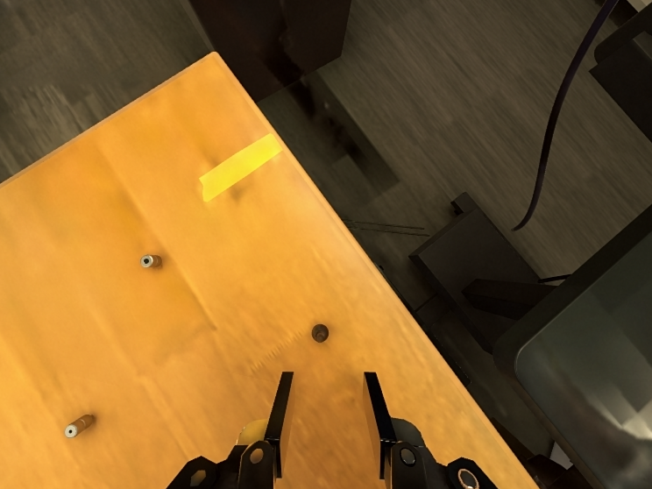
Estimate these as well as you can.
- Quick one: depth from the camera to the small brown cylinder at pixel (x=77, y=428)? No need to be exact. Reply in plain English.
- The small brown cylinder at pixel (x=77, y=428) appears at a camera distance of 16 centimeters.
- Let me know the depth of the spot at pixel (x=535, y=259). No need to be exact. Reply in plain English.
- The z-distance from the camera to the spot at pixel (x=535, y=259) is 95 centimeters.
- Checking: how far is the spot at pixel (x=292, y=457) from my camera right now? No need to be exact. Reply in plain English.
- The depth of the spot at pixel (x=292, y=457) is 17 centimeters.
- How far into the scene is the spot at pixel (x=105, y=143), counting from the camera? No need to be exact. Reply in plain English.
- Relative to the camera, the spot at pixel (x=105, y=143) sits at a depth of 19 centimeters.
